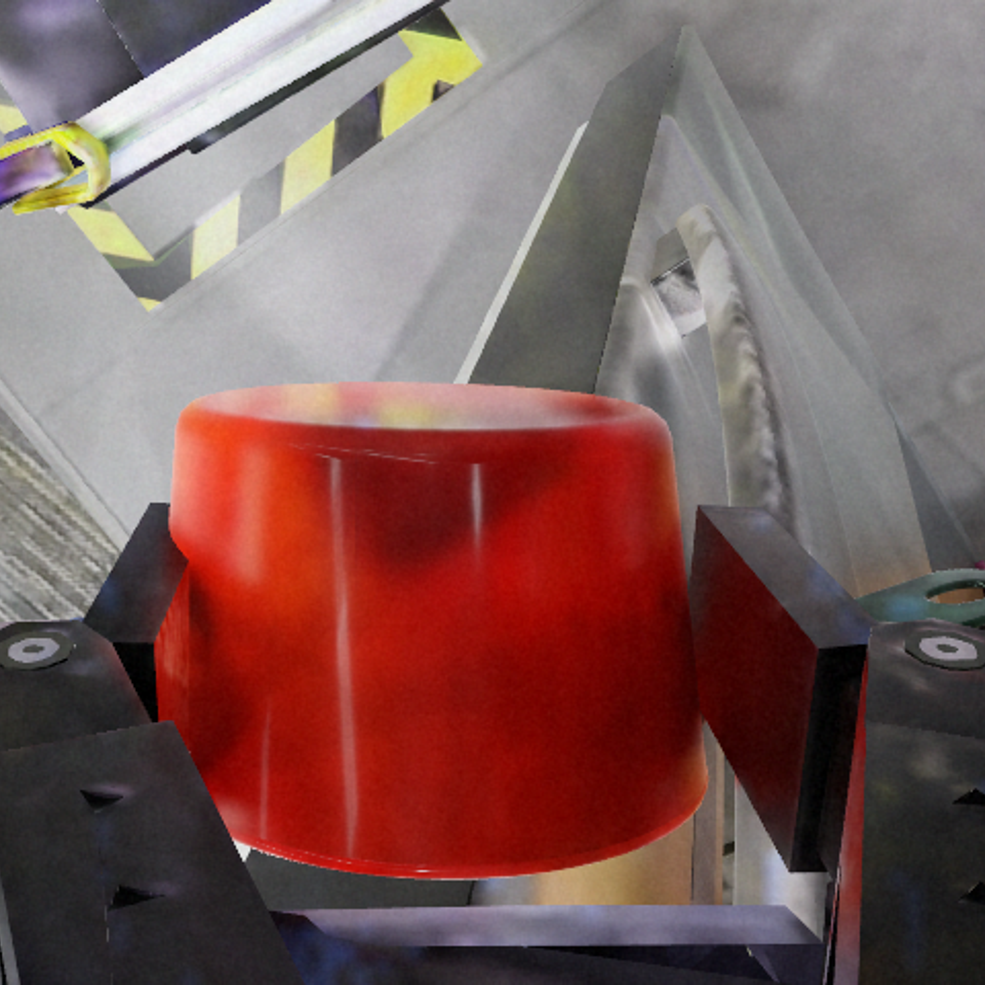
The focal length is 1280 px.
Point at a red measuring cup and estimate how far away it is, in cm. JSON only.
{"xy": [388, 534], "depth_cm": 10.9}
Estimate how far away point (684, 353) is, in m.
0.545
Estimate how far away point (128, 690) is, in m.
0.088
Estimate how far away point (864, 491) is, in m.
0.814
